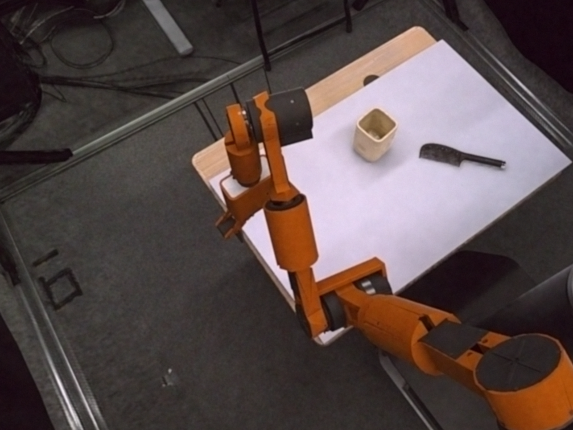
1. How far is the black comb at pixel [503, 163] from me, looking through this camera? Answer in cm. Digits only.
132
2. Could you estimate how much farther the folding chair at pixel [266, 59] is from the camera than the spot at pixel [105, 356]? Answer in cm. Digits only.
40
3. Need the farther of the spot at pixel [150, 29] and the beige square cup at pixel [370, 133] from the camera.
spot at pixel [150, 29]
4. Estimate the distance from the camera to the spot at pixel [202, 109]. Answer in cm. Digits only.
217
